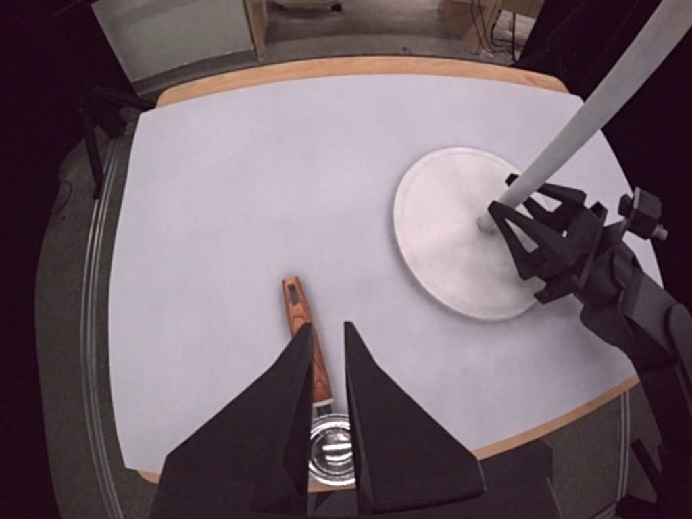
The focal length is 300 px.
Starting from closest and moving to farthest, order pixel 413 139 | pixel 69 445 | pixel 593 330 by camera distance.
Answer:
pixel 593 330 → pixel 413 139 → pixel 69 445

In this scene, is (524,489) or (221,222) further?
(221,222)

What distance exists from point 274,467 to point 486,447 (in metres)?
0.321

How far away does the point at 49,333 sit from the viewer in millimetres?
808

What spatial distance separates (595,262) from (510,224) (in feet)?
0.422

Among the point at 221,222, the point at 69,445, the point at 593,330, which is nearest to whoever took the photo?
the point at 593,330

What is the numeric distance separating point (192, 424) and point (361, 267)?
240 mm

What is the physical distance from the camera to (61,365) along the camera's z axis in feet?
2.544

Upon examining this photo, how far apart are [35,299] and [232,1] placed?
5.165 feet

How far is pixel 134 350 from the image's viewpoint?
0.267 metres

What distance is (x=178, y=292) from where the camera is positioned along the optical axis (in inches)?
11.39

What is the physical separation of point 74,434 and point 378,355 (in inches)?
51.45

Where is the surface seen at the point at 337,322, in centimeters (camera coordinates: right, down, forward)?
(-0.8, 6.0, 28.6)

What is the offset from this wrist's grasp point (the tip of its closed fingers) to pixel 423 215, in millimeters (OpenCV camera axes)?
(88, -75, 195)

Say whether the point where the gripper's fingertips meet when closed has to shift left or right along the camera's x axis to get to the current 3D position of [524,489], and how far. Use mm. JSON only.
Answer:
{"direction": "right", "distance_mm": 36}

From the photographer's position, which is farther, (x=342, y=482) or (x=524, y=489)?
(x=342, y=482)

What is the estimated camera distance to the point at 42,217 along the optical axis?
0.906m

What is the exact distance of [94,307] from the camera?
0.849m

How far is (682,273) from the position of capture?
0.673m

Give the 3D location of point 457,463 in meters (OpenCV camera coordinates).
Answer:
(0.019, 0.034, 0.041)

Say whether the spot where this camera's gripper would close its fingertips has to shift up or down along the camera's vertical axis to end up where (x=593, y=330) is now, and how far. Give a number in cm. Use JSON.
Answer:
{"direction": "down", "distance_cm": 4.2}

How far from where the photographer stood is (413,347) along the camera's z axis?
0.916 feet

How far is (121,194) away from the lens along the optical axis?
99.6cm

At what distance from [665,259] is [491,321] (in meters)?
1.292

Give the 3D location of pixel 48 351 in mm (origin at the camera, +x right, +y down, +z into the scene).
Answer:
(-1238, 385, 785)

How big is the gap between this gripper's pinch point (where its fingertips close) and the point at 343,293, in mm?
180

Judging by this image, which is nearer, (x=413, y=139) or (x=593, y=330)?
(x=593, y=330)
